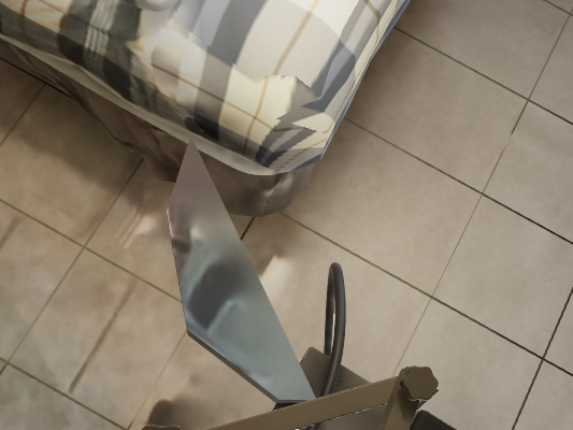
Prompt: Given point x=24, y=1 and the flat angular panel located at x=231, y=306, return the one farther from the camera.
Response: point x=24, y=1

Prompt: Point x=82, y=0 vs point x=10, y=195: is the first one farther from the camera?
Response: no

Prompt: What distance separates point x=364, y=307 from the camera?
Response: ~2.01 m

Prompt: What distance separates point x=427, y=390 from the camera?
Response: ~0.61 m

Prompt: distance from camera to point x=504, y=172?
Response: ~2.15 m

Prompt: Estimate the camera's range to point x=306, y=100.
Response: ~1.42 m

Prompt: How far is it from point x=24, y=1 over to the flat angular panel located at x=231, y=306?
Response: ~0.73 m

